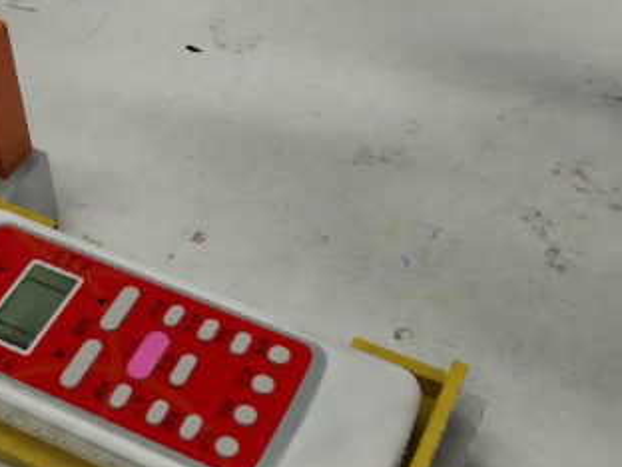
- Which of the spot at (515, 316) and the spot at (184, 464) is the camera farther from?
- the spot at (515, 316)
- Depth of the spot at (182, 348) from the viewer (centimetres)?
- 23.5 centimeters
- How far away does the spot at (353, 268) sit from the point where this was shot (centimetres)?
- 32.9 centimeters
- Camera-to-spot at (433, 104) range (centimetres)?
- 38.8 centimeters
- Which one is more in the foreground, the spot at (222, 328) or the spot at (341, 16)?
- the spot at (222, 328)
